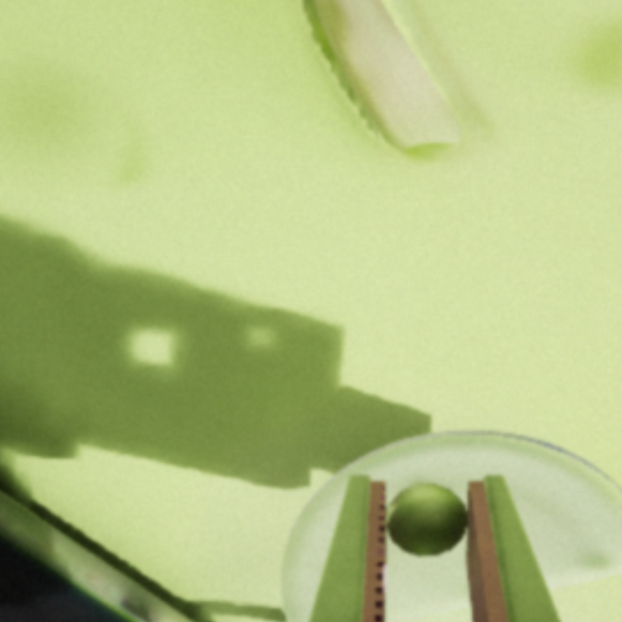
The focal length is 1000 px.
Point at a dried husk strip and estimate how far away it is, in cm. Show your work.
Location: (381, 65)
Edges: (346, 78), (405, 41)
Size in the image = sqrt((405 - 346)**2 + (78 - 41)**2) = 70 px
Physical size ~ 1.2 cm
Depth = focal length * physical size / size in the image = 1000 * 1.2 / 70 = 17.1 cm
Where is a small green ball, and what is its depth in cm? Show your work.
Location: (436, 531)
Edges: (387, 520), (467, 520)
Size in the image = 467 - 387 = 80 px
Physical size ~ 1.6 cm
Depth = focal length * physical size / size in the image = 1000 * 1.6 / 80 = 20.0 cm
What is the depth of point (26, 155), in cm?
18.6
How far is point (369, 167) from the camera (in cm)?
18.7
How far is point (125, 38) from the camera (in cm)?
17.5
